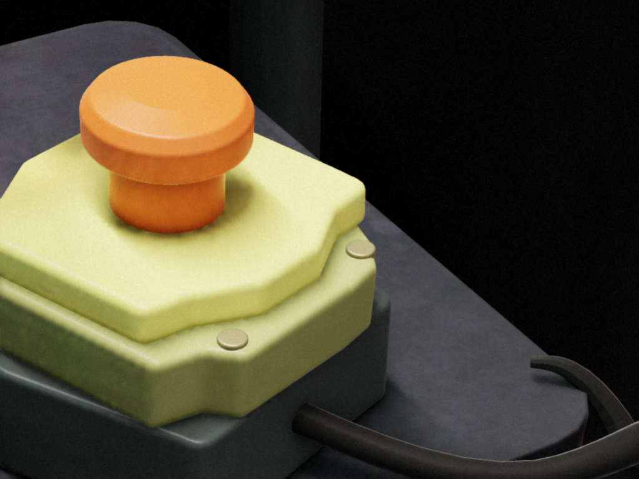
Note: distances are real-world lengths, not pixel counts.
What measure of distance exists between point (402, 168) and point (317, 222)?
0.793 m

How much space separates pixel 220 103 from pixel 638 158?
70.5 centimetres

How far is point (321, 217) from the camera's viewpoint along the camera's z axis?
0.608m

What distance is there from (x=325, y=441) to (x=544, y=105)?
713mm

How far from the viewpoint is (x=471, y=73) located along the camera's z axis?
1.333 m

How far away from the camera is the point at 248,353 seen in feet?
1.901

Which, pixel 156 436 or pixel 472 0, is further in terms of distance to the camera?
pixel 472 0

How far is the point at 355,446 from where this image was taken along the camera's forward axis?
610mm

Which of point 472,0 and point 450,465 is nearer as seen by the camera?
point 450,465

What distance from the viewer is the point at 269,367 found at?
589 mm

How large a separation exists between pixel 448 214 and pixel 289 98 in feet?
1.016

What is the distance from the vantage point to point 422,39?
52.96 inches

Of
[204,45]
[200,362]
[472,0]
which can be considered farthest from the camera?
[204,45]

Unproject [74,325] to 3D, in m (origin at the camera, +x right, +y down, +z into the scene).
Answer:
(-0.056, 0.020, 0.587)

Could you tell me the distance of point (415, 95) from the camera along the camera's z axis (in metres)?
1.366

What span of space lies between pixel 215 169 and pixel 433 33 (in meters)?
0.762

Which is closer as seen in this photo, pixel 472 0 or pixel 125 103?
pixel 125 103

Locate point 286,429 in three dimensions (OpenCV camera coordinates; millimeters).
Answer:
(-8, 45, 610)

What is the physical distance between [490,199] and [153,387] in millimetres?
797

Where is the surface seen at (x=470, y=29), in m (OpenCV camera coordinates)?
(0.078, -0.108, 1.320)

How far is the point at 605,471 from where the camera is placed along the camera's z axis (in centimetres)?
61.8

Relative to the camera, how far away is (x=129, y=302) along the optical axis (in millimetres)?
577

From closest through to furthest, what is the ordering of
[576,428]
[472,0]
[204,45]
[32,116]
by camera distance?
1. [576,428]
2. [32,116]
3. [472,0]
4. [204,45]
